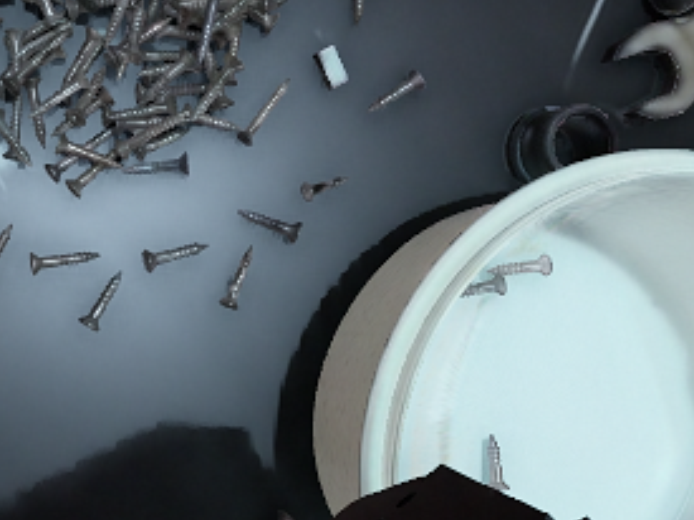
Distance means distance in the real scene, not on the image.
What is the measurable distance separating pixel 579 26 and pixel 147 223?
144mm

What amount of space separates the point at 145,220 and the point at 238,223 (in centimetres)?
2.7

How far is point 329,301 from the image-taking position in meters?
0.235

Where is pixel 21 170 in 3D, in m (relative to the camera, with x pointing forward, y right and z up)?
(0.199, -0.088, 0.025)

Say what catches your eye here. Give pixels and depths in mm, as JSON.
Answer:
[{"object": "silver open-end wrench", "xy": [685, 66], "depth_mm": 273}]

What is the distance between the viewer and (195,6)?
0.202m

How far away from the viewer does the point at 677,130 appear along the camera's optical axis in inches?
11.04

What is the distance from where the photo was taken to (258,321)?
226mm

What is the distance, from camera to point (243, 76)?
224mm

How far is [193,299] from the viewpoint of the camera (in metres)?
0.218

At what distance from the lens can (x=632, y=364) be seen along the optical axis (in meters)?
0.271

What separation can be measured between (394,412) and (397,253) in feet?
0.210

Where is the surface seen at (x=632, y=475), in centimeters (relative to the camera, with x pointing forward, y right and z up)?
(27.1, 8.2, -6.7)

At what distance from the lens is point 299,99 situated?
231 mm

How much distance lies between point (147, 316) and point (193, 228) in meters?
0.028
